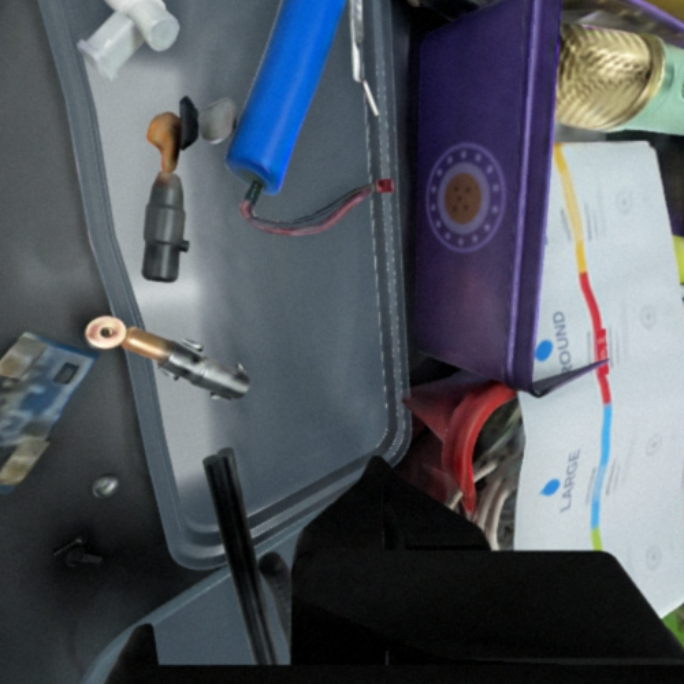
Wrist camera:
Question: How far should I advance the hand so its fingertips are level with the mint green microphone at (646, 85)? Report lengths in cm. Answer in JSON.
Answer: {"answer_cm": 1.3}

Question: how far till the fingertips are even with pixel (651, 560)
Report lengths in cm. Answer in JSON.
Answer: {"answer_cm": 0.7}

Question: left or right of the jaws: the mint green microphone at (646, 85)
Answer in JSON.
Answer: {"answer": "right"}

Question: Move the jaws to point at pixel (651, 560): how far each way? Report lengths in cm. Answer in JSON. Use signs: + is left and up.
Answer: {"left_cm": -12.8, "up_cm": -5.3}

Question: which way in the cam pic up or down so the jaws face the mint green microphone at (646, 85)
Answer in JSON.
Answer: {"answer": "up"}

